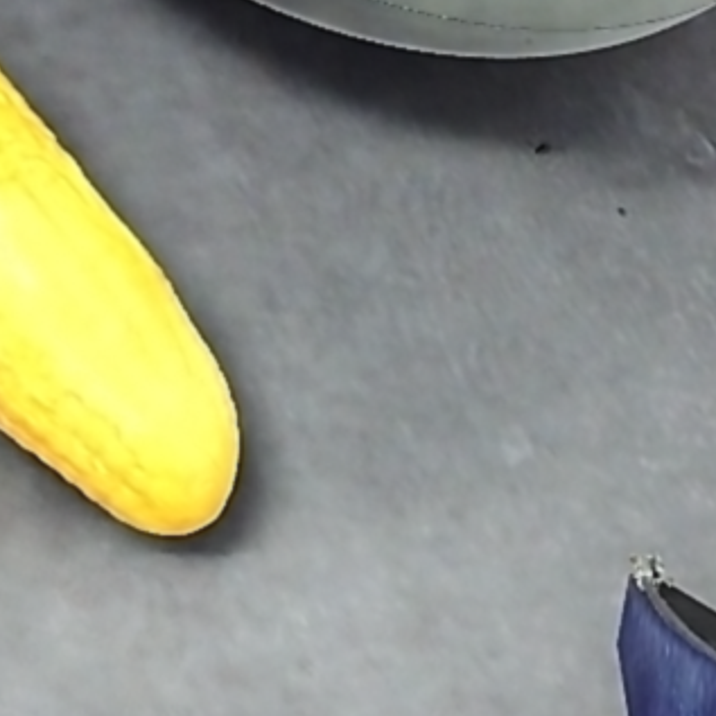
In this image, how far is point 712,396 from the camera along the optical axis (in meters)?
0.289

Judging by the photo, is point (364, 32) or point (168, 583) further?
point (364, 32)

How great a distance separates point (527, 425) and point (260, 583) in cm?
7.1

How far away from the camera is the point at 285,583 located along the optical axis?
23.2 cm

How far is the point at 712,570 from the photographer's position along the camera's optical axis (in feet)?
0.890

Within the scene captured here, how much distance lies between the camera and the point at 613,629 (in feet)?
0.841

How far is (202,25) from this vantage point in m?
0.273

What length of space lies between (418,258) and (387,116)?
1.40 inches

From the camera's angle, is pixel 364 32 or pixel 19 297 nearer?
pixel 19 297

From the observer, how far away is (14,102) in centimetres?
20.8

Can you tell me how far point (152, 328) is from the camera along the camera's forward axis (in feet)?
0.672

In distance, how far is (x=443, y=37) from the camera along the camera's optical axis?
0.258 meters

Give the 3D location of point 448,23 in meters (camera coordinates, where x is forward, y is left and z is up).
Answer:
(0.252, -0.017, 0.066)

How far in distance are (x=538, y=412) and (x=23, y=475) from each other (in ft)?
0.365

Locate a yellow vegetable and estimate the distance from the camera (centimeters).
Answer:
(71, 348), 19.6 centimeters

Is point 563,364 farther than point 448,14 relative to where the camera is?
Yes

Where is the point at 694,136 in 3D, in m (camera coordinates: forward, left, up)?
(0.318, -0.082, 0.054)

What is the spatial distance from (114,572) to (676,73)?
0.642ft
